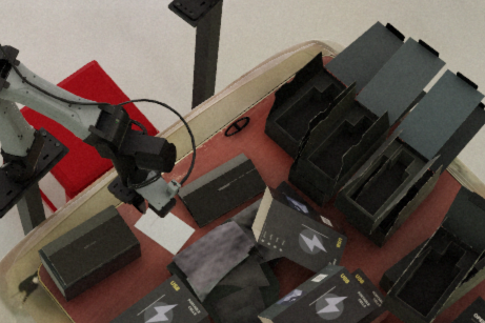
Prompt: For my lab report, what is the width of the flat black box at (109, 243)? Reply in plain English.
Response: Close to 10 centimetres.

Prompt: Depth to the black box at (405, 172), please. Reply in plain English.
Response: The camera is 238 centimetres from the black box at (405, 172).

Prompt: The flat black box at (109, 243) is how far from the camera? Reply in plain English.
Response: Roughly 237 centimetres.

Prompt: Tell me how wide the printed sleeve at (302, 230) is. Reply in plain English.
Response: It measures about 19 centimetres.

Prompt: What distance is the white paper leaflet at (157, 229) from the camera at? Reply in plain English.
Response: Maybe 247 centimetres.

